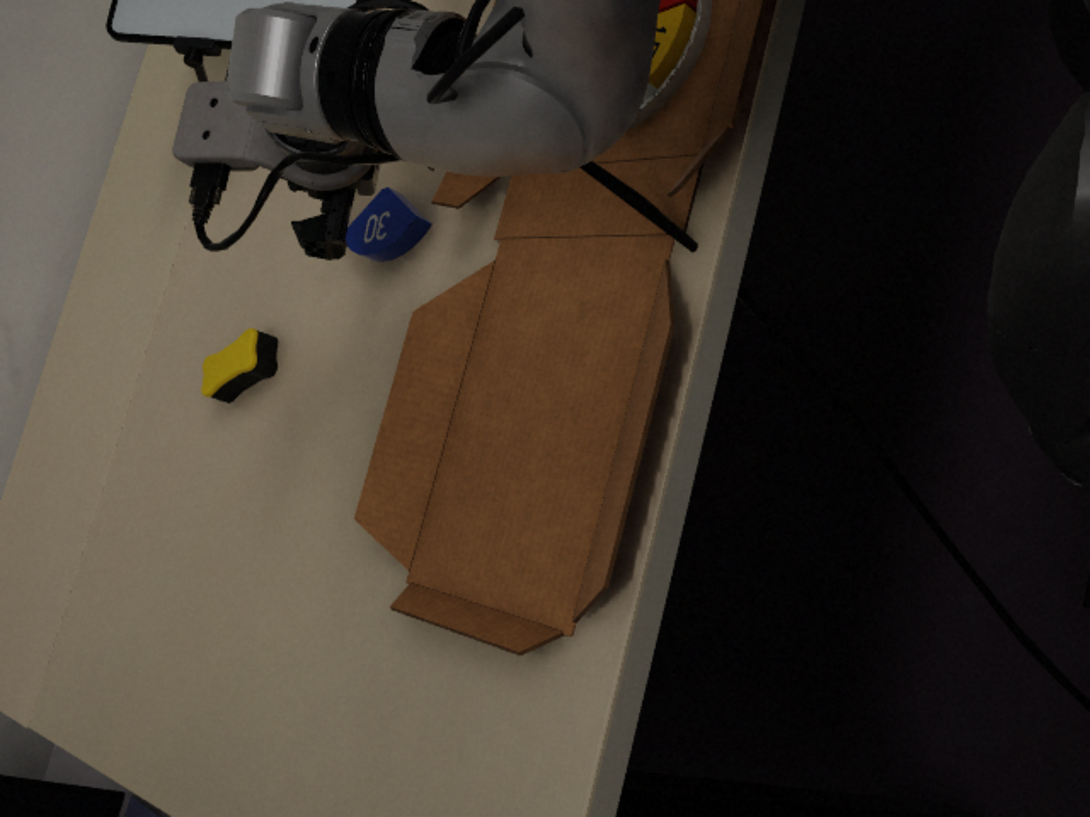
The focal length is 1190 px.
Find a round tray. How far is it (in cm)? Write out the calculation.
Location: (651, 108)
Edge pixels: (643, 120), (711, 8)
Apparent span = √((711 - 643)² + (120 - 8)²) = 131 px
Real span ≈ 7.3 cm
Distance from the camera = focal length · real span / apparent span = 1190 · 7.3 / 131 = 66.3 cm
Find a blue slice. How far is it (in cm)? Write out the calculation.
Location: (385, 239)
Edge pixels: (361, 255), (412, 204)
Apparent span = √((412 - 361)² + (255 - 204)²) = 72 px
Real span ≈ 5.3 cm
Distance from the camera = focal length · real span / apparent span = 1190 · 5.3 / 72 = 87.6 cm
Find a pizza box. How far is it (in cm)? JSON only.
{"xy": [527, 509], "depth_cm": 67.4}
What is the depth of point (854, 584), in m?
1.38
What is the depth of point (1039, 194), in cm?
61.3
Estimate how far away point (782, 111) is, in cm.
164.9
